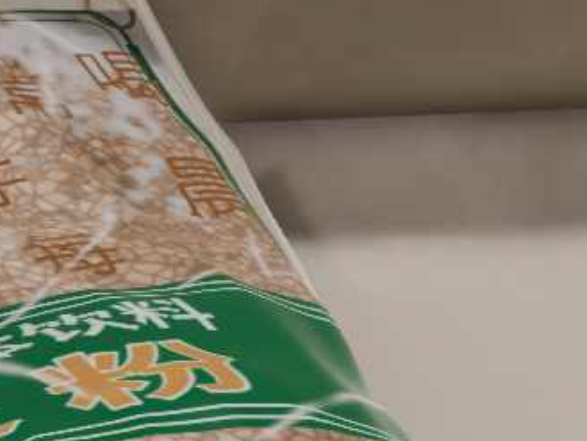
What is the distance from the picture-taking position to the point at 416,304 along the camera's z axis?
692mm

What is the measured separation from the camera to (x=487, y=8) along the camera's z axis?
2.289 feet

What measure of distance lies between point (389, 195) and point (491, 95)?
0.028 meters

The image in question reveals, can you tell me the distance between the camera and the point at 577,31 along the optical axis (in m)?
0.703

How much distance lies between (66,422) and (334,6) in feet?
0.533

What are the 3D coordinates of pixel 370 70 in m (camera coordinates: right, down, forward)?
(0.014, -0.028, 0.710)

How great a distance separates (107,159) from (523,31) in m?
0.103

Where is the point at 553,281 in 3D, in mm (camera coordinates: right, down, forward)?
(47, 11, 694)

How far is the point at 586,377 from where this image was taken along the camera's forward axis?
68.0 cm

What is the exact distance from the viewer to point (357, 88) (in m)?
0.714

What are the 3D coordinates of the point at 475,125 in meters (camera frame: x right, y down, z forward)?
(0.034, -0.018, 0.718)

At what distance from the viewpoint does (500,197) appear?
0.707m

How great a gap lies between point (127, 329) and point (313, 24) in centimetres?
13.8

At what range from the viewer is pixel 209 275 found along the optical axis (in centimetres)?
60.2

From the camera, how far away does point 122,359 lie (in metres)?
0.569

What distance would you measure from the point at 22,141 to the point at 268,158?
0.095 metres

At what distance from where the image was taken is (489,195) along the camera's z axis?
70.7 cm

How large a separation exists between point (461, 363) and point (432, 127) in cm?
5.6
